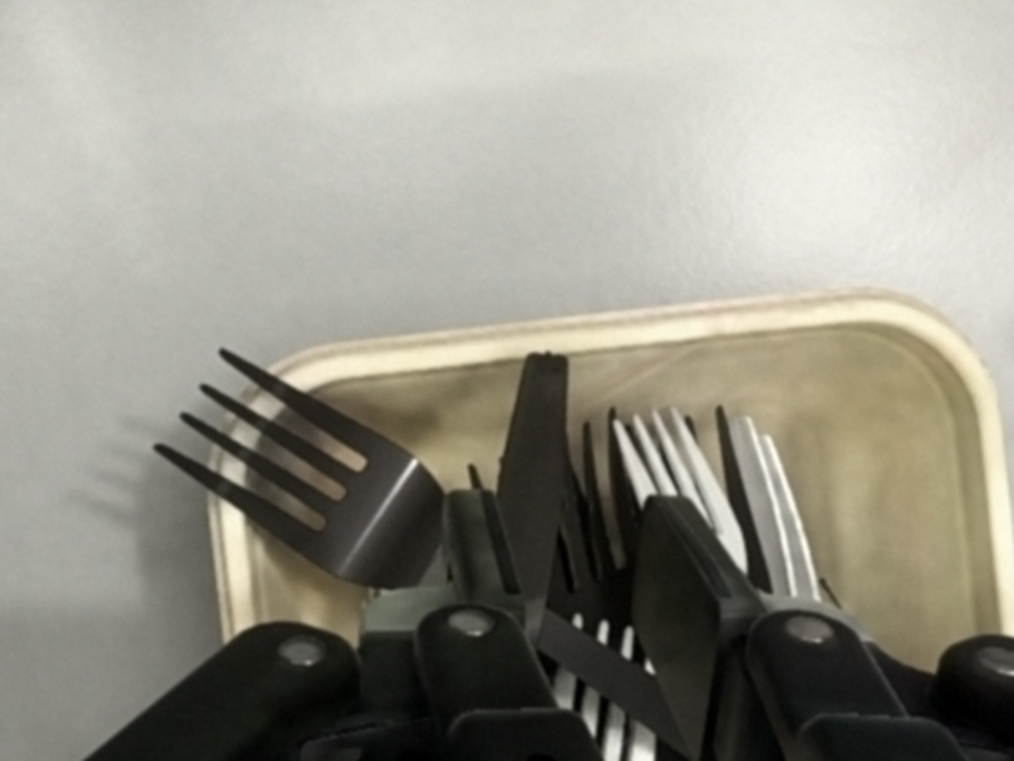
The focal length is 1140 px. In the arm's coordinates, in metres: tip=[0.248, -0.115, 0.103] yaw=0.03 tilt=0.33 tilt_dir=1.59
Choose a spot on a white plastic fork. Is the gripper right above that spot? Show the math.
White plastic fork: pixel (703, 479)
Going straight down, the gripper lands at: (522, 523)
Offset right in the image: about 0.043 m
Offset up in the image: about 0.007 m
Image right, in the arm's axes = (cos(yaw), sin(yaw)) = (cos(0.03), sin(0.03)) = (1.000, 0.030)
Image up, in the arm's axes = (-sin(yaw), cos(yaw)) = (-0.030, 1.000)
Move = offset right * image right + offset up * image up = 0.043 * (1.000, 0.030) + 0.007 * (-0.030, 1.000) = (0.043, 0.008) m
New position = tip + move = (0.248, -0.115) + (0.043, 0.008) = (0.291, -0.107) m
Distance to move = sqrt(0.043^2 + 0.008^2) = 0.044 m
Lined up (within 0.02 m)? 0.044 >= 0.02, so no
